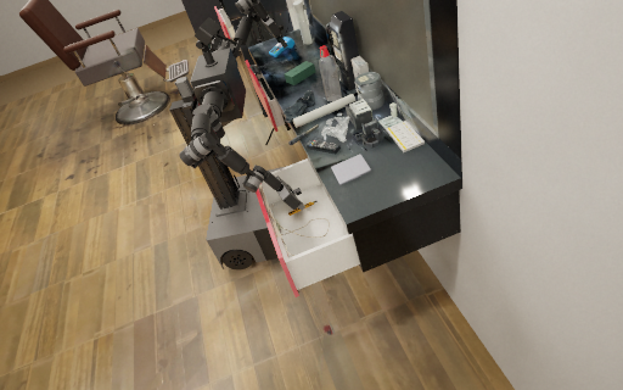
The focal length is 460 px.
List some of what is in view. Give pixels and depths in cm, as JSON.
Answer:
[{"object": "round jar", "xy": [372, 95], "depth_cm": 207.6}, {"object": "clear bottle", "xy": [327, 65], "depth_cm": 211.9}, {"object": "black telephone", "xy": [340, 21], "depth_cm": 210.2}, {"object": "white square slab", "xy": [359, 165], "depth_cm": 183.3}, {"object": "green rectangular block", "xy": [299, 70], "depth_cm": 248.7}]

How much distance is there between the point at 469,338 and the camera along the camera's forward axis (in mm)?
2191

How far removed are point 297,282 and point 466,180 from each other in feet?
2.416

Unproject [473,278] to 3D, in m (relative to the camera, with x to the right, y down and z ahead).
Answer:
(0.687, 0.352, 1.940)

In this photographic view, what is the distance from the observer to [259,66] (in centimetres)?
277.3

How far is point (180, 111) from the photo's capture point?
7.756 feet

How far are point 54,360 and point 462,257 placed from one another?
2382 mm

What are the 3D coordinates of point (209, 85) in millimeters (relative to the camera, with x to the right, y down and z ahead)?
(-470, -504, 2123)

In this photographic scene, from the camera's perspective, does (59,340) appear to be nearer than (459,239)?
No

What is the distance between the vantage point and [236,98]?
2252 millimetres

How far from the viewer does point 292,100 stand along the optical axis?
7.773 ft

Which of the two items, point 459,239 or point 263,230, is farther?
point 263,230

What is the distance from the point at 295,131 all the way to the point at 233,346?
3.967ft

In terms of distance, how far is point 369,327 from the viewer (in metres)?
2.360

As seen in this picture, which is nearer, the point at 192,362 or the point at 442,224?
the point at 442,224

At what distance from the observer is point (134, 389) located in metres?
2.419

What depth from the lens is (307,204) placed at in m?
2.127

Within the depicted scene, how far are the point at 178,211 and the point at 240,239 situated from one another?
3.263 feet
